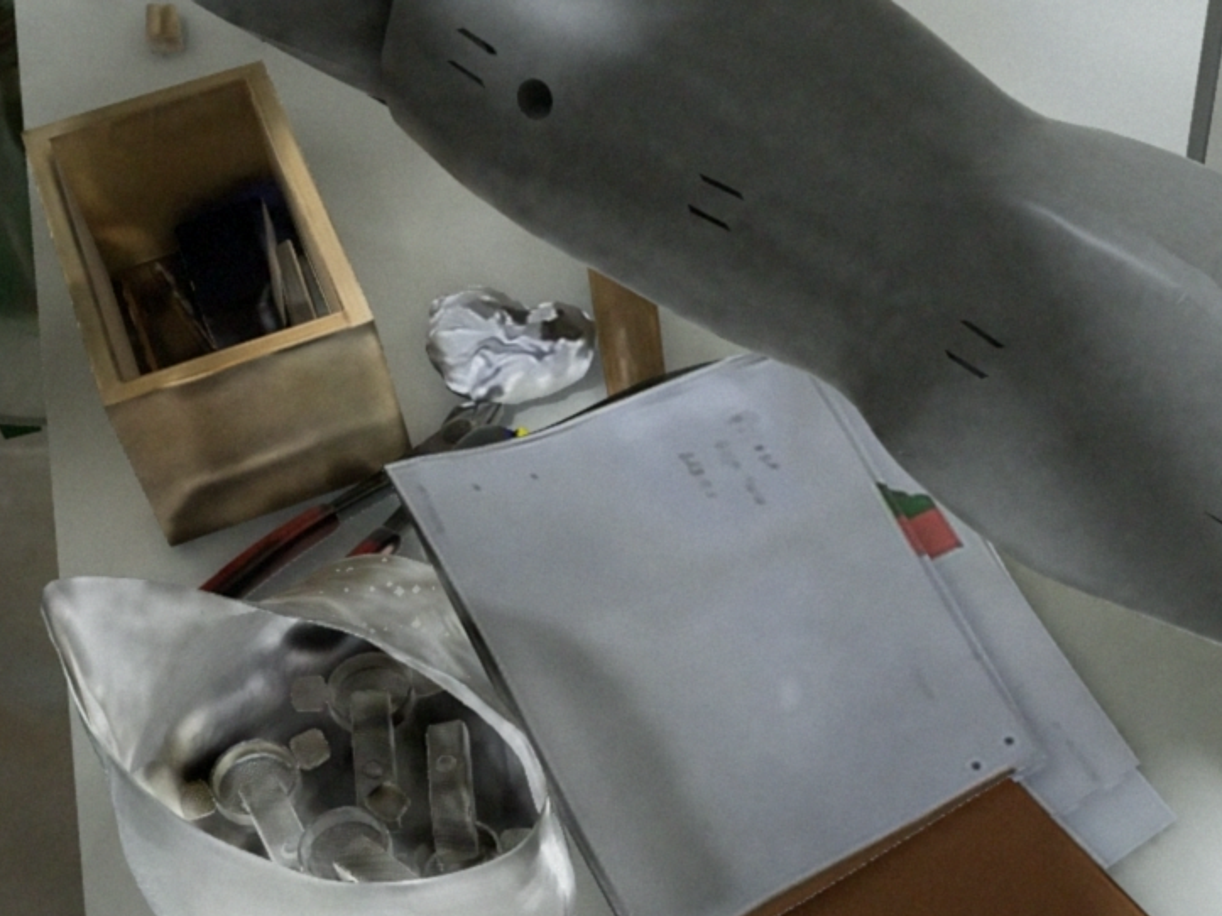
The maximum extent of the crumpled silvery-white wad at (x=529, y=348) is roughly 7.5 cm.
